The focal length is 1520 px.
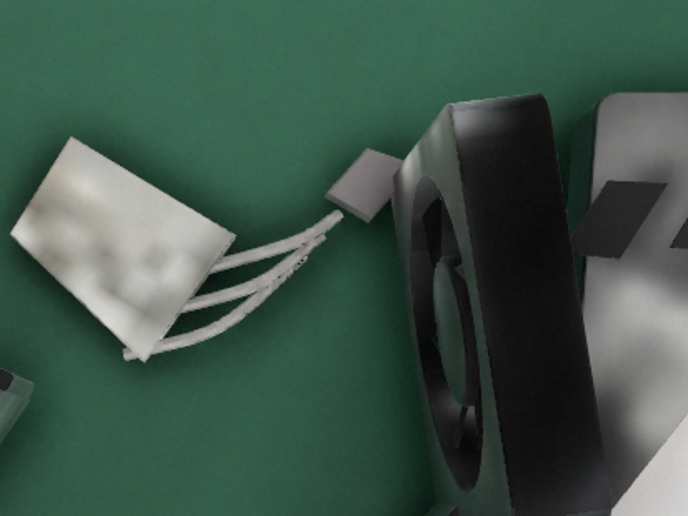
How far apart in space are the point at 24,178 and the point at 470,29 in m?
0.085

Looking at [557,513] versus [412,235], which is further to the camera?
[412,235]

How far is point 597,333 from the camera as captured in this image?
0.845 ft

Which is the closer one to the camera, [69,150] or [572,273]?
[572,273]

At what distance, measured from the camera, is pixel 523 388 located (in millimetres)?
208

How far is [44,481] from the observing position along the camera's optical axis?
0.263 m

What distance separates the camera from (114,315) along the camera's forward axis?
260 mm

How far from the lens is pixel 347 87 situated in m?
0.277

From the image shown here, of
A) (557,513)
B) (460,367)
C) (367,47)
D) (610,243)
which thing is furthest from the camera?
(367,47)

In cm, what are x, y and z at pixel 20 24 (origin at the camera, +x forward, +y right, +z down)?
(27.2, -5.8, -4.2)

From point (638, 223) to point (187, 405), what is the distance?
0.276 feet

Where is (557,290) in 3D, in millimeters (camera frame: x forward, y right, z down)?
(210, 29, 4)

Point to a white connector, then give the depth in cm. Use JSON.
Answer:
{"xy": [122, 225], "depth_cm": 26.2}

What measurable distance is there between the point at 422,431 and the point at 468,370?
0.043m

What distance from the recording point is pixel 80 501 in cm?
26.3

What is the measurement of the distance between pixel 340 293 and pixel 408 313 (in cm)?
1.3

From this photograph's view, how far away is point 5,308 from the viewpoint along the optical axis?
0.266m

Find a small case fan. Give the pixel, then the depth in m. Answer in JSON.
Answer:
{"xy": [545, 440], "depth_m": 0.207}

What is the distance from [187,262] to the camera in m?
0.263
